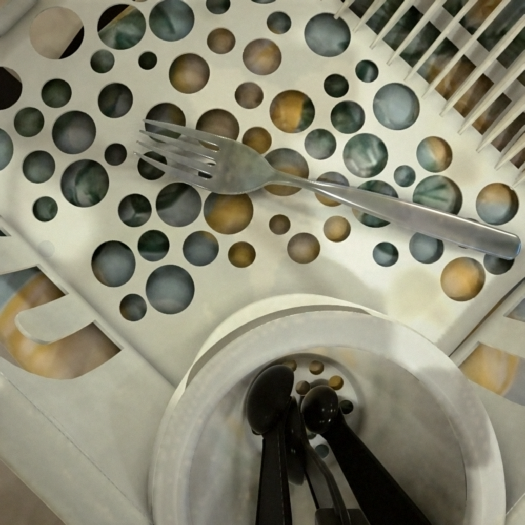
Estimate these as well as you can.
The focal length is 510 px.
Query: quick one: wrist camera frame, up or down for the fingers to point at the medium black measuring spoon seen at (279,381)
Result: In my own camera frame, to point at the medium black measuring spoon seen at (279,381) I have to go up.
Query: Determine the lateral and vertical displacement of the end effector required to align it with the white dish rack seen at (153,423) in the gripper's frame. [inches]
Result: The horizontal and vertical correction to target the white dish rack seen at (153,423) is 2.6 inches to the left and 0.6 inches up.
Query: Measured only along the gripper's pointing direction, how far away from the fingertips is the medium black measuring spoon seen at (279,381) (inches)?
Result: The approach-axis offset between the TCP and the medium black measuring spoon seen at (279,381) is 3.6 inches.
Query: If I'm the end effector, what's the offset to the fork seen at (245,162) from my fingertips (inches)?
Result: My fingers reach the fork seen at (245,162) once I move 1.0 inches to the left, 5.5 inches up and 4.4 inches forward.
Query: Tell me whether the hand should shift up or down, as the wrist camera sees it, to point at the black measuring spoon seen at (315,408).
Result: In my own camera frame, to point at the black measuring spoon seen at (315,408) I have to go up.
